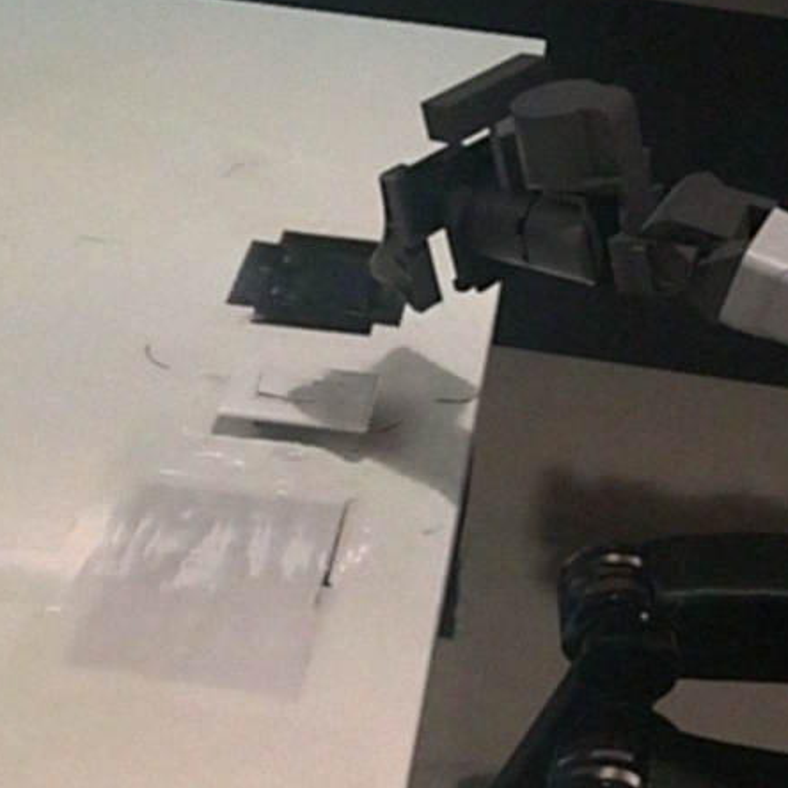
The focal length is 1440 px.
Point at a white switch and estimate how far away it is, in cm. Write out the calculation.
Pixel: (350, 412)
Edges: (227, 389), (372, 407)
Span in the image = √((372 − 227)² + (407 − 389)²) = 146 px
Real span ≈ 11.0 cm
Depth = focal length × real span / span in the image = 1440 × 11.0 / 146 = 108.5 cm
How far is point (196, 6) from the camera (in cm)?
168.8
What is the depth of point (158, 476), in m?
1.039
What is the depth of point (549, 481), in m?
2.196
